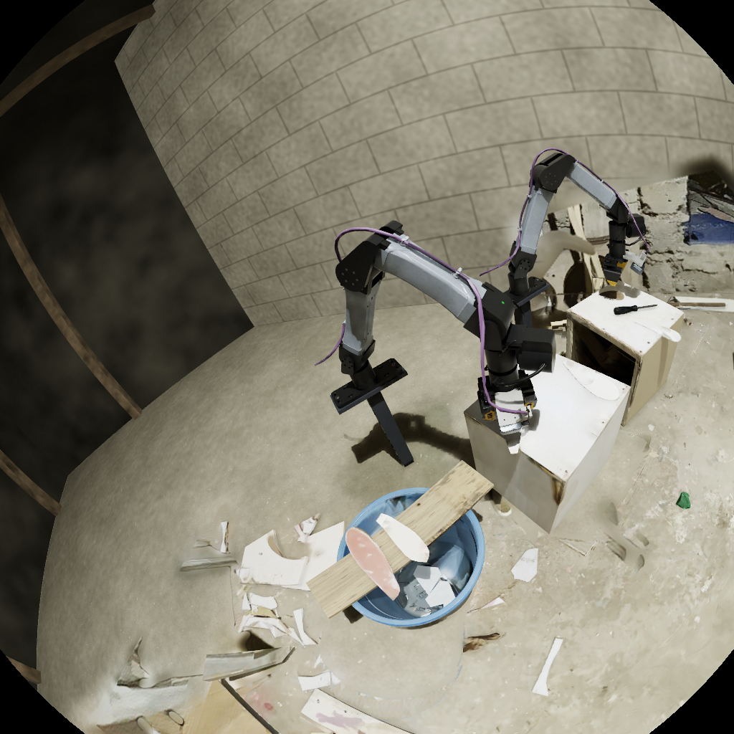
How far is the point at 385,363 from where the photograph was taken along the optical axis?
2.898ft

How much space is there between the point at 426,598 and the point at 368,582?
295 mm

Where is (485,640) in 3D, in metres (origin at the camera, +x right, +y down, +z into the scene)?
(0.290, 0.669, 0.539)

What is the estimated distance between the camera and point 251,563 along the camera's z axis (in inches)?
36.63

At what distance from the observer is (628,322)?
2.378ft

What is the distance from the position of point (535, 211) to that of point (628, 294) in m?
0.471

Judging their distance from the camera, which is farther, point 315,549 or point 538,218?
point 315,549

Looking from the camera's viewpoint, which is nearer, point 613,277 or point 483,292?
point 483,292

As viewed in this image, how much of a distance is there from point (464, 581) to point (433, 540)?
295 mm

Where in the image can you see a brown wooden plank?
(444, 505)

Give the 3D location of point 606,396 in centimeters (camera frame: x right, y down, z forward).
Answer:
(55.5, 6.7, 59.2)

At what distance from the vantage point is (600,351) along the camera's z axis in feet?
3.362

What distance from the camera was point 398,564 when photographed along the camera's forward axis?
542 mm

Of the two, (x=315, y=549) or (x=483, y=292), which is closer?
(x=483, y=292)

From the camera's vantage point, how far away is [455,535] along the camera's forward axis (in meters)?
0.736

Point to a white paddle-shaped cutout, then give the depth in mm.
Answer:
[406, 535], 584 mm

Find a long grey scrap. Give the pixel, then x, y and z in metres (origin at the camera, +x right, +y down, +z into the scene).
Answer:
[245, 663], at (-0.328, 0.801, 0.551)

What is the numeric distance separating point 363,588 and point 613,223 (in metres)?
1.144

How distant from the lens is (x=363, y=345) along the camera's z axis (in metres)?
0.715

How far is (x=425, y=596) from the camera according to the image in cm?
69.6
